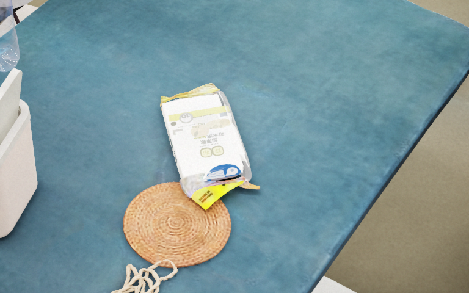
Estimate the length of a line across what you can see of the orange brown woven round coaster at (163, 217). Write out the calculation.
Real span ≈ 15.9 cm
Edges: (127, 207), (224, 246)
Apparent span = sqrt((224 - 127)^2 + (246 - 207)^2) = 105 px
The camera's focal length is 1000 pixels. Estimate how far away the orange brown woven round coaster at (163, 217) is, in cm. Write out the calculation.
Distance from the camera = focal length * real span / apparent span = 1000 * 15.9 / 105 = 151.4 cm
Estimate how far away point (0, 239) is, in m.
1.445
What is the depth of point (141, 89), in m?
1.669
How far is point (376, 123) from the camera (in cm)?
163.9
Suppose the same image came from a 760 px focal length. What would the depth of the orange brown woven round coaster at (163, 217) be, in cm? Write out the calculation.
Distance from the camera = focal length * real span / apparent span = 760 * 15.9 / 105 = 115.1 cm
